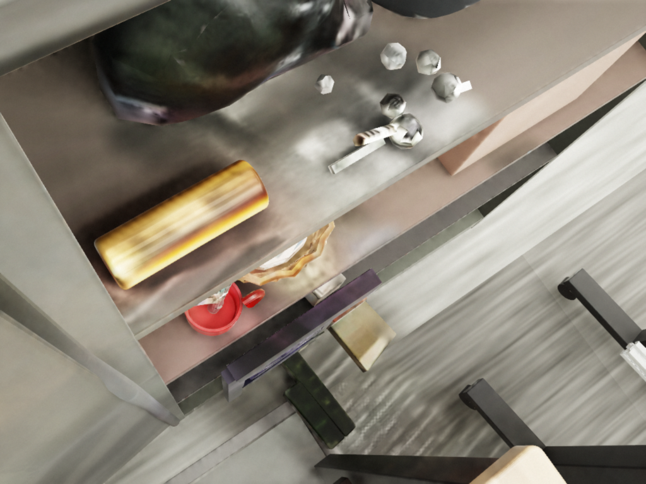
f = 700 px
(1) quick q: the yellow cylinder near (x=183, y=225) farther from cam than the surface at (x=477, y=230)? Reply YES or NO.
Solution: NO
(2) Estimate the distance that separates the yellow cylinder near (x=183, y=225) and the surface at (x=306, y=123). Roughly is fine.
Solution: 0.14 m
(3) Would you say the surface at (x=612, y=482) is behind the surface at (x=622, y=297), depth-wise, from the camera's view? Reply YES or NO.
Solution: NO
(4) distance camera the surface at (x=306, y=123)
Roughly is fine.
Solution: 0.55 m
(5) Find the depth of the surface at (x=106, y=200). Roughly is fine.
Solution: 0.51 m
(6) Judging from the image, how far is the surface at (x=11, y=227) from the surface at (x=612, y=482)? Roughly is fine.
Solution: 1.36 m
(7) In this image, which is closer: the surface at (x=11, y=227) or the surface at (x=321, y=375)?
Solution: The surface at (x=11, y=227)
